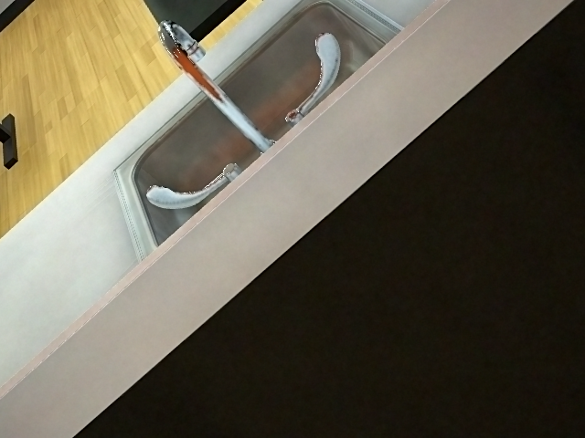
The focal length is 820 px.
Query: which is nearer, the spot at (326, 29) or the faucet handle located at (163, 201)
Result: faucet handle located at (163, 201)
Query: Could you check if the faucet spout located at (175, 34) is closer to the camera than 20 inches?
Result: no
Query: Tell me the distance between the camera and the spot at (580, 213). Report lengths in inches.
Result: 42.3
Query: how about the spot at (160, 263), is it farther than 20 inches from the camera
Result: yes
